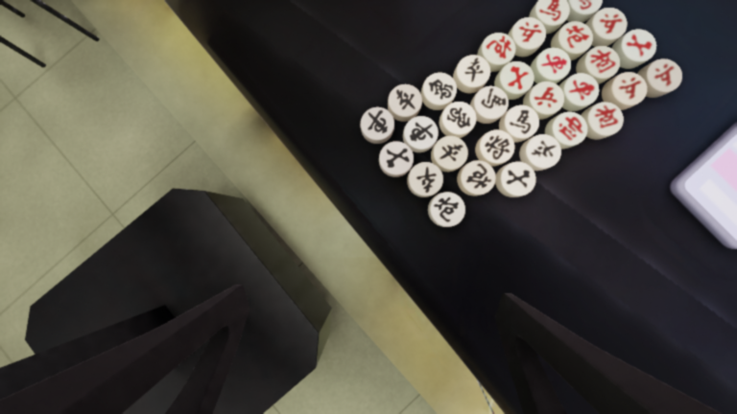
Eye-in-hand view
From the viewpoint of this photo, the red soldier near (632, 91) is 8.0 inches away.
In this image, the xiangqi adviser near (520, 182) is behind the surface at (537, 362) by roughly 4.4 inches.
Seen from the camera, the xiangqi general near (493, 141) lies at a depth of 8.0 inches.
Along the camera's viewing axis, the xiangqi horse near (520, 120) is 8.0 inches out.
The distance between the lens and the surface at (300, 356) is 26.8 inches.
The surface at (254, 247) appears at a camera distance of 28.6 inches.
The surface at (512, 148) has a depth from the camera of 8.0 inches.
